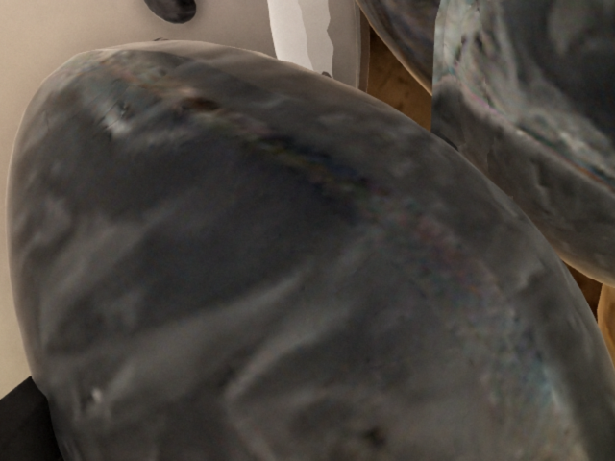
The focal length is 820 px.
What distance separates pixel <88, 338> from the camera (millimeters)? 87
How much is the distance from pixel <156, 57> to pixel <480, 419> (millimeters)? 56
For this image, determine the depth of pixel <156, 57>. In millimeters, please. 98
